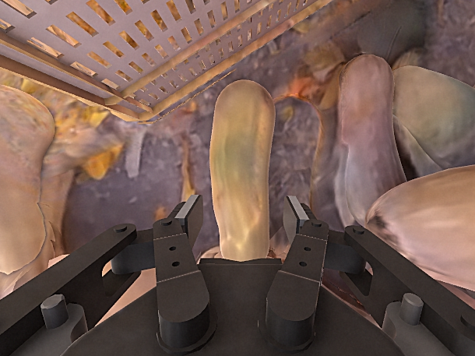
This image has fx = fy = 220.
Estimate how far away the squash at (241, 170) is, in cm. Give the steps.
Physical size: about 8.1 cm
Edges: (210, 169), (268, 171)
Size in the image = sqrt((268 - 210)^2 + (171 - 169)^2) = 58 px
Depth = focal length * physical size / size in the image = 220 * 8.1 / 58 = 30.7 cm
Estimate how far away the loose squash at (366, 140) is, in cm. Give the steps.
Physical size: about 6.9 cm
Edges: (345, 143), (394, 137)
Size in the image = sqrt((394 - 345)^2 + (143 - 137)^2) = 49 px
Depth = focal length * physical size / size in the image = 220 * 6.9 / 49 = 31.0 cm
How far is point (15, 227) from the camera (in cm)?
30.7
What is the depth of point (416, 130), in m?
0.31
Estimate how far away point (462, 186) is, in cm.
21.5
